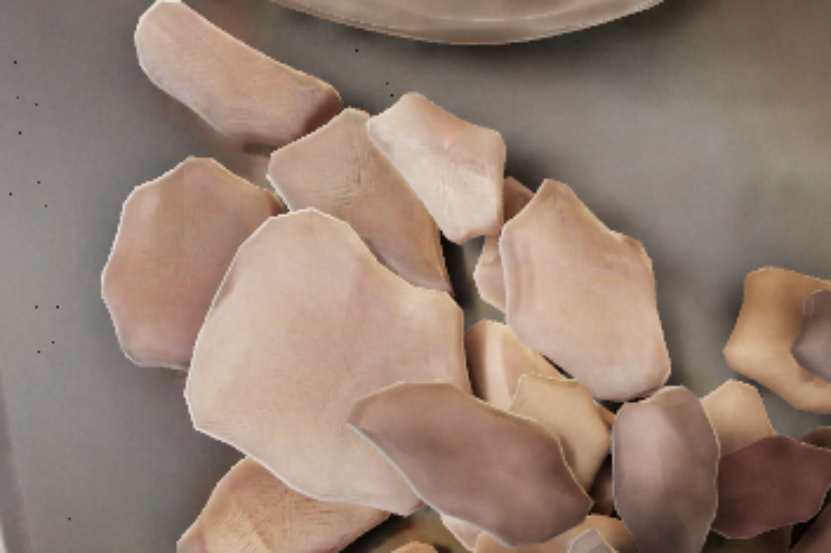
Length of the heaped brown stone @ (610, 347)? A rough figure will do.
Approx. 4 centimetres.

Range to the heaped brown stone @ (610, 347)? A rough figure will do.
Approx. 13 centimetres.

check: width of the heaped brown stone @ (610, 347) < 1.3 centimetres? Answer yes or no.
No.

